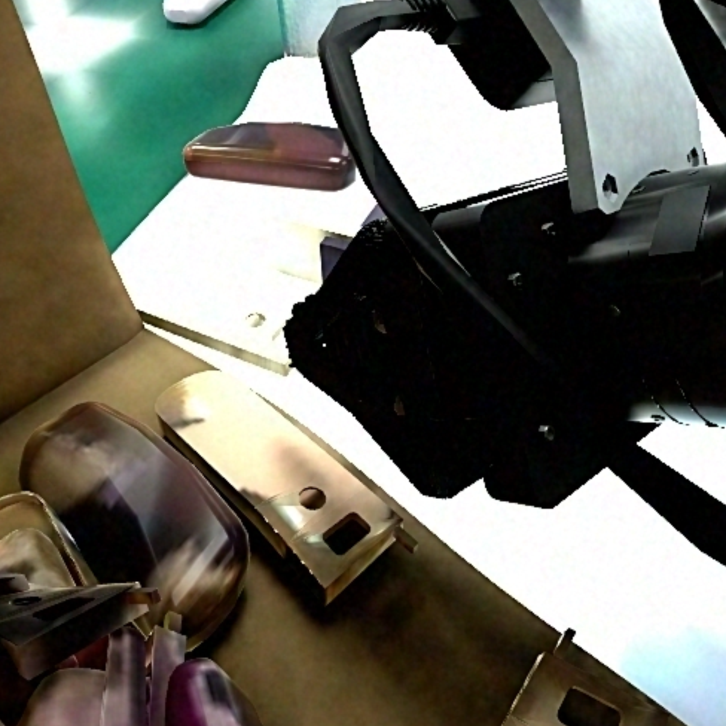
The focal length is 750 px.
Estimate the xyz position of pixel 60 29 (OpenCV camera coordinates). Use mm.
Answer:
(-243, -268, 582)

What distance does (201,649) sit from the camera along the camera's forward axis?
0.231 metres

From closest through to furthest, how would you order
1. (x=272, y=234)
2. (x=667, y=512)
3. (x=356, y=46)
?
1. (x=667, y=512)
2. (x=356, y=46)
3. (x=272, y=234)

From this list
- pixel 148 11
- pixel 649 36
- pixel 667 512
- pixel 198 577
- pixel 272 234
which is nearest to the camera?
pixel 667 512

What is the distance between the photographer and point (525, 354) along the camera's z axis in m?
0.107

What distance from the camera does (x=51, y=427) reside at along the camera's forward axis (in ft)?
0.860

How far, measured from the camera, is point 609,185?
16.0 cm

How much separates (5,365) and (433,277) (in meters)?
0.227

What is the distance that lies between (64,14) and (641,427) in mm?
607

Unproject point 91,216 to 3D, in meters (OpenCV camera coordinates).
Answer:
(-0.104, -0.056, 0.281)

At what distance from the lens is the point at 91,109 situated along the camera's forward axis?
48.9 centimetres

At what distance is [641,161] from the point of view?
16.6 cm

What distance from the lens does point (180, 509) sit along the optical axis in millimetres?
231

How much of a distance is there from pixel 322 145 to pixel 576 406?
0.320 m

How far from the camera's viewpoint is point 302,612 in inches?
9.39

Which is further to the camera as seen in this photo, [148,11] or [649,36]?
[148,11]

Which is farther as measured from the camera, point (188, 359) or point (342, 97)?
point (188, 359)

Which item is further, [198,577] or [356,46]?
[198,577]

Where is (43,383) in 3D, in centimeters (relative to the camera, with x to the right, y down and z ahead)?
(-12.9, 0.8, 29.9)

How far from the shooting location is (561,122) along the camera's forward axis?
0.156 metres

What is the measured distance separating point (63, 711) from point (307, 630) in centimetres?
9.3

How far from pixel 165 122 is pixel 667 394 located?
40.4 cm

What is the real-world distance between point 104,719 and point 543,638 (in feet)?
0.430
